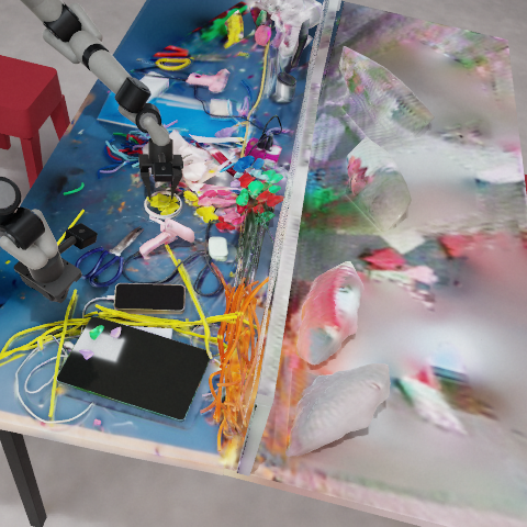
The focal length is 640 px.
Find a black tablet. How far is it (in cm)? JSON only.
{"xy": [129, 367], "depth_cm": 123.9}
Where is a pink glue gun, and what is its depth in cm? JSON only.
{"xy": [216, 81], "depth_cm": 191.9}
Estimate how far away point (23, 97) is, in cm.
235.8
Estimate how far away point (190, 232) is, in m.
1.451
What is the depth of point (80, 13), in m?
1.504
